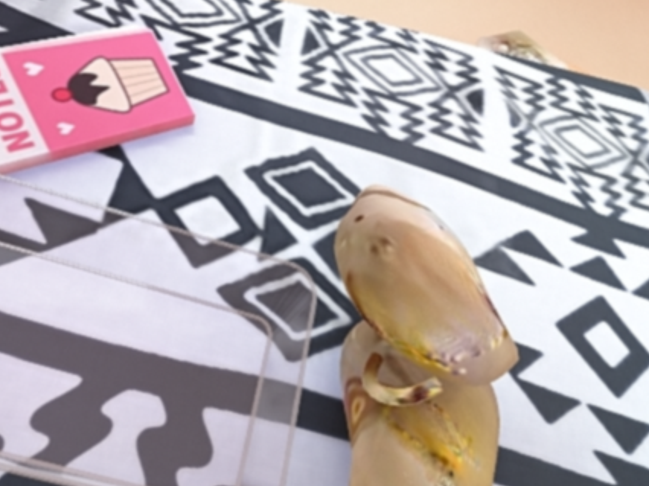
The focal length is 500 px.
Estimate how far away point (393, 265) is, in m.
0.186
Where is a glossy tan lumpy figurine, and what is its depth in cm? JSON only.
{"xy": [422, 466], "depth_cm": 18.9}
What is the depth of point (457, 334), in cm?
17.8
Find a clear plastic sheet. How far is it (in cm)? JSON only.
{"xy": [101, 363], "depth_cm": 23.4}
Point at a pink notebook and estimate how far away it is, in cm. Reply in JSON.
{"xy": [38, 110], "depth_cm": 28.1}
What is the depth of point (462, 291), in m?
0.187
